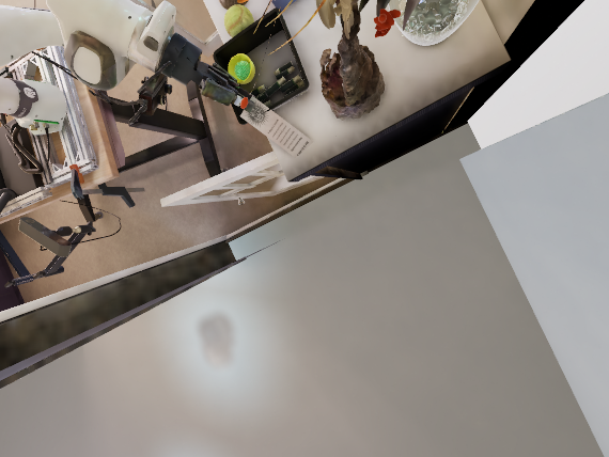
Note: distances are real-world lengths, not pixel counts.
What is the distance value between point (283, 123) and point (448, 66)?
32.3 cm

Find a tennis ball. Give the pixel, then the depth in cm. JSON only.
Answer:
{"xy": [240, 18], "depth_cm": 62.6}

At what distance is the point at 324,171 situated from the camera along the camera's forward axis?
0.887m

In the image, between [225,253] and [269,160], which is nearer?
[269,160]

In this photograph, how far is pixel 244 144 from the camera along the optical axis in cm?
188.2

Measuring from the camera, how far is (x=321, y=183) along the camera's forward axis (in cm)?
178.1

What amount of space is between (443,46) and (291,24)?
30.8cm

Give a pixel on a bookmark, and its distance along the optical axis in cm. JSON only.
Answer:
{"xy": [286, 140], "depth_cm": 67.4}

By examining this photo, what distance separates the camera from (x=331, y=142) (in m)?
0.662

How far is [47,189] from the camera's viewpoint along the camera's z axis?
3.978 ft

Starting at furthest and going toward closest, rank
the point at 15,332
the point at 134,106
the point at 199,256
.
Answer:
the point at 199,256 → the point at 134,106 → the point at 15,332

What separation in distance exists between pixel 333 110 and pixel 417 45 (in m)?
0.187

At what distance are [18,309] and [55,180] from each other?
54.1 cm

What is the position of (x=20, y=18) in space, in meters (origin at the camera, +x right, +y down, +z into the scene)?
(-0.529, -0.392, 0.554)

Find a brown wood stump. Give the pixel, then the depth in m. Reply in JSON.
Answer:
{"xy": [360, 92], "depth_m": 0.556}

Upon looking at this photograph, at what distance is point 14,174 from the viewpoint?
4.091ft

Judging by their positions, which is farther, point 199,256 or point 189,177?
point 189,177

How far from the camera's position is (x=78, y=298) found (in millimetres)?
1102

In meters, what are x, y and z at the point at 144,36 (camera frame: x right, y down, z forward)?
(-0.253, -0.304, 0.479)

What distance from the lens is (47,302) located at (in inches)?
37.20
